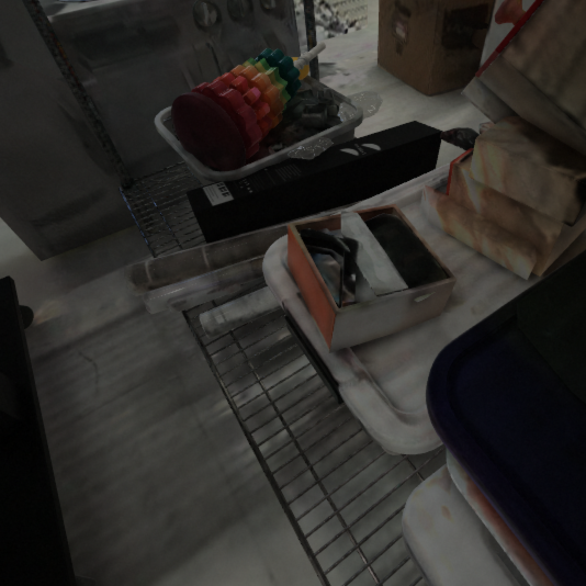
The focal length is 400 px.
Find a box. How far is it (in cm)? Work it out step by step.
Position in the image: (503, 183)
Edges: (497, 262), (543, 130)
Apparent size = sqrt((543 - 497)^2 + (262 - 130)^2) = 140 px
Real size: about 15.0 cm
Distance from the camera = focal length * real size / apparent size = 400 * 15.0 / 140 = 42.9 cm
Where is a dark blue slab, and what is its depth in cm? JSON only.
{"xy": [526, 432], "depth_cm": 27.9}
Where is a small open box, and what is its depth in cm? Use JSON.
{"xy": [337, 331], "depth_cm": 37.0}
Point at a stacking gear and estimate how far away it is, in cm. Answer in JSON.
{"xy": [255, 80], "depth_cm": 70.2}
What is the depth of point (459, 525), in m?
0.301
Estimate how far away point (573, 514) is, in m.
0.249
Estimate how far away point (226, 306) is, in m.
0.591
